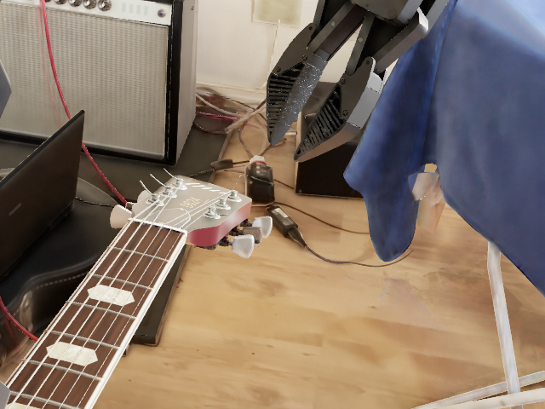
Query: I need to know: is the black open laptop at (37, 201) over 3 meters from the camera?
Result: No
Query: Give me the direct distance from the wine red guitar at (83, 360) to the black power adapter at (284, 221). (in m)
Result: 1.64
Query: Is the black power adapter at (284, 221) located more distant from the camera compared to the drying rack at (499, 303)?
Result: Yes
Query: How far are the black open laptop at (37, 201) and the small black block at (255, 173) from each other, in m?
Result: 0.63
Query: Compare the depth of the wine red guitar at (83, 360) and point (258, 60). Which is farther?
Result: point (258, 60)
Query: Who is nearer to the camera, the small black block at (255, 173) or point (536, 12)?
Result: point (536, 12)
